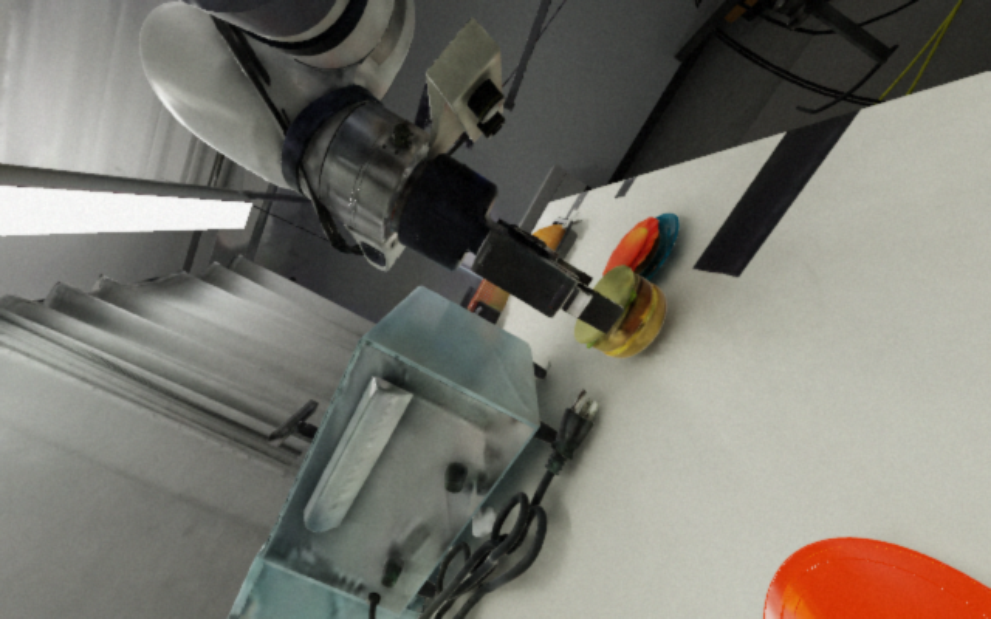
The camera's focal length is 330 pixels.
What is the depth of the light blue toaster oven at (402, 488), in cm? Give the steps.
Physical span ≈ 17.3 cm
Opposite edges: (311, 445), (470, 521)
Span in the image = √((470 − 311)² + (521 − 445)²) = 176 px
Depth = focal length × physical span ÷ span in the image = 330 × 17.3 ÷ 176 = 32.4 cm
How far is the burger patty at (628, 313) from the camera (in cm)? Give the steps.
Physical span ≈ 5.9 cm
Opposite edges: (607, 350), (647, 281)
Span in the image = √((647 − 607)² + (350 − 281)²) = 80 px
Depth = focal length × physical span ÷ span in the image = 330 × 5.9 ÷ 80 = 24.3 cm
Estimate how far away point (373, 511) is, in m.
0.333
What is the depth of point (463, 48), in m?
0.169
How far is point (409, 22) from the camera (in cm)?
22.5
